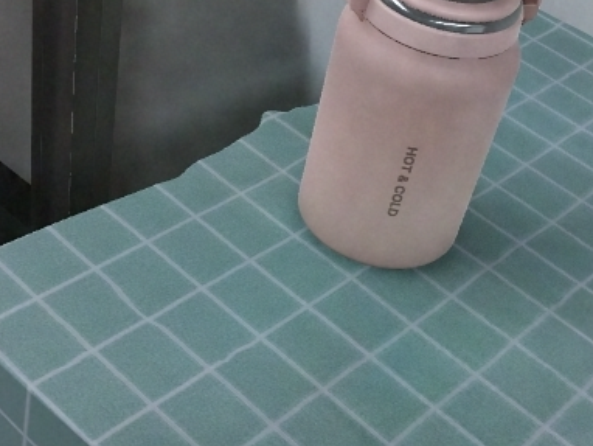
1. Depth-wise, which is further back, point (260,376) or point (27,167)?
point (27,167)
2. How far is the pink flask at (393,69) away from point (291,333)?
15.7 centimeters
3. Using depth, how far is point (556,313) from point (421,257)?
9.0 centimeters
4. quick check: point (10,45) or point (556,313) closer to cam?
point (556,313)
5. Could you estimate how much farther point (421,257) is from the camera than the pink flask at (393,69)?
8.4 centimeters
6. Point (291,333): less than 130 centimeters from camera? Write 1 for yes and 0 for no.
1
